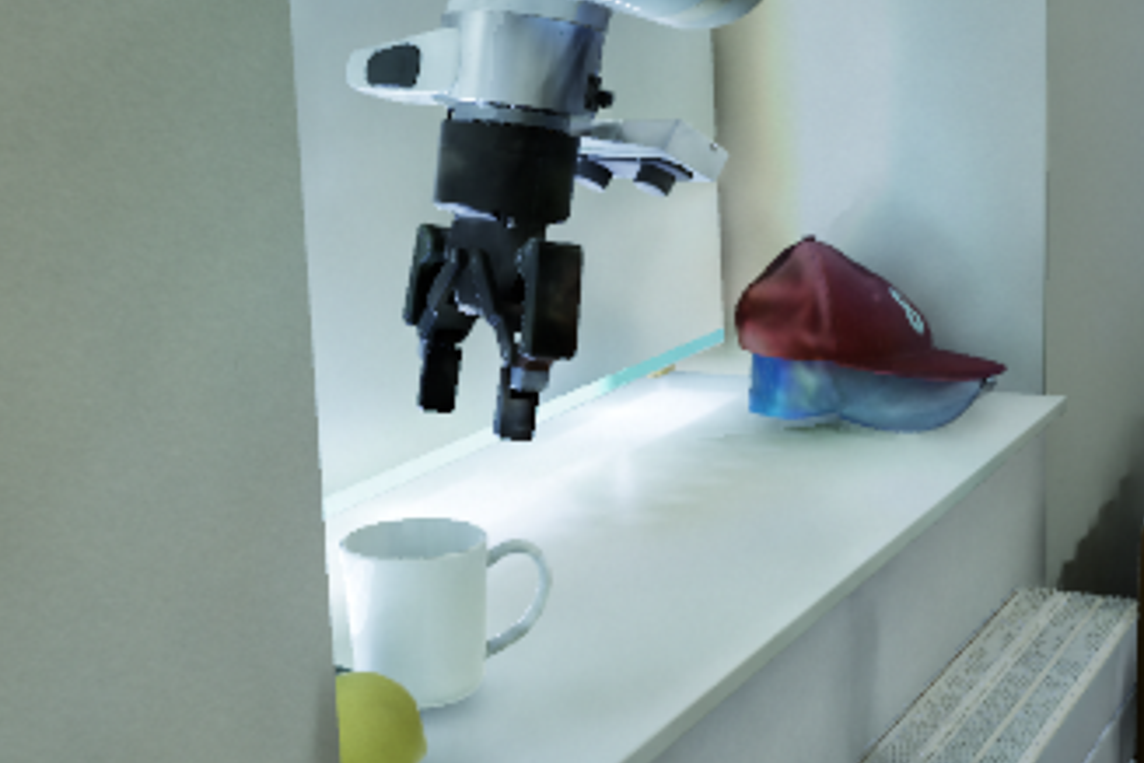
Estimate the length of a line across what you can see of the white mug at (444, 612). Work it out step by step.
True size ~ 12.2 cm
Edges: (346, 612), (541, 612)
Apparent size = 541 - 346 = 195 px
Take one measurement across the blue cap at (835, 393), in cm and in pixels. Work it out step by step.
True size ~ 21.8 cm
Edges: (752, 385), (968, 408)
Apparent size = sqrt((968 - 752)**2 + (408 - 385)**2) = 217 px
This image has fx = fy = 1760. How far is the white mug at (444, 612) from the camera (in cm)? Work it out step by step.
Depth = focal length * true size / apparent size = 1760 * 12.2 / 195 = 110.1 cm
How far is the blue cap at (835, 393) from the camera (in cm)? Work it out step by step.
Depth = focal length * true size / apparent size = 1760 * 21.8 / 217 = 176.8 cm
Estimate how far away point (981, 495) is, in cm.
163.7
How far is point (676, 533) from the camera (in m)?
1.418
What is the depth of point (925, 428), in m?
1.693
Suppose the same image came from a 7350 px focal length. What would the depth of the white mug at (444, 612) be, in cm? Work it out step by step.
Depth = focal length * true size / apparent size = 7350 * 12.2 / 195 = 459.8 cm
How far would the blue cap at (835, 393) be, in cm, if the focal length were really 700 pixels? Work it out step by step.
Depth = focal length * true size / apparent size = 700 * 21.8 / 217 = 70.3 cm
